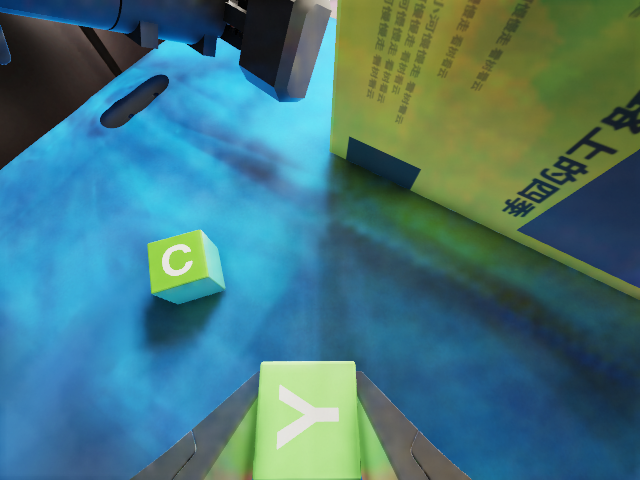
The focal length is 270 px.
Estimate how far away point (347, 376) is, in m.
0.08
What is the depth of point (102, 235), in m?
0.19
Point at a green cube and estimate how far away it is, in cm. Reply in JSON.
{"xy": [183, 269], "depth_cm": 14.6}
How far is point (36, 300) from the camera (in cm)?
16.9
